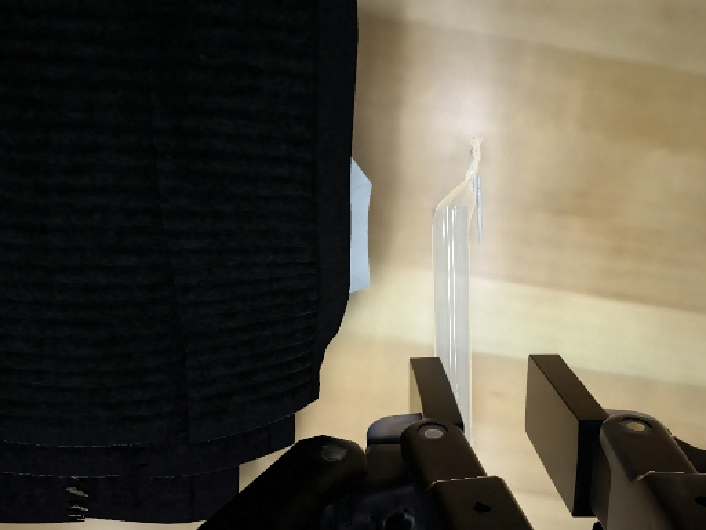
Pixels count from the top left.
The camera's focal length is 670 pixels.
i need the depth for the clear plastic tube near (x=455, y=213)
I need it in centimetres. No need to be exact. 21 centimetres
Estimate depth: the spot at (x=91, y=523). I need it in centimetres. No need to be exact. 25 centimetres
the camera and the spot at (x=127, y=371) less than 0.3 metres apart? Yes
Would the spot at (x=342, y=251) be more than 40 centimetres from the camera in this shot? No
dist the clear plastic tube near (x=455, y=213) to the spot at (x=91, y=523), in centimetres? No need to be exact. 18 centimetres
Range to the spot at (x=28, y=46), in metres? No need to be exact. 0.18 metres
